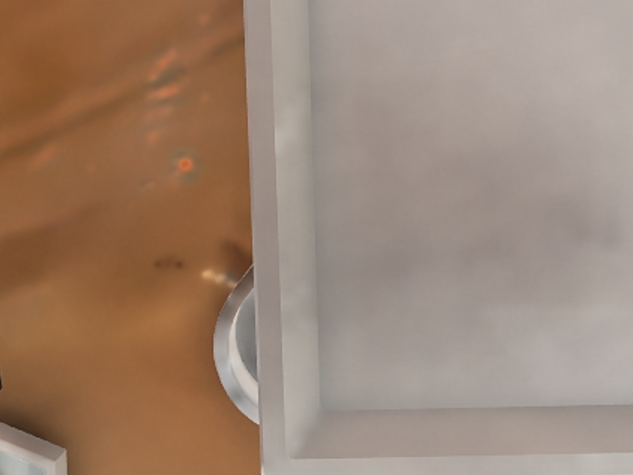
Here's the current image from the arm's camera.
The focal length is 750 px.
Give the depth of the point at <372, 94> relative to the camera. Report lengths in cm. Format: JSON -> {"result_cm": 12.3}
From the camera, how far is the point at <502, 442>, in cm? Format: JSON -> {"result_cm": 12.1}
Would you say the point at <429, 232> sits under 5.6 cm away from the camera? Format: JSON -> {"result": false}
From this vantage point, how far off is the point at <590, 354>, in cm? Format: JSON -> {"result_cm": 12.5}
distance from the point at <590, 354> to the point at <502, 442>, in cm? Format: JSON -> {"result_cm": 2.1}
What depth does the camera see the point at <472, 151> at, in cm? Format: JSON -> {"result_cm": 12.3}
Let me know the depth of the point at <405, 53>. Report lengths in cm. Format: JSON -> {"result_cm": 12.2}
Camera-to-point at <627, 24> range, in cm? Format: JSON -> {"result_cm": 12.0}
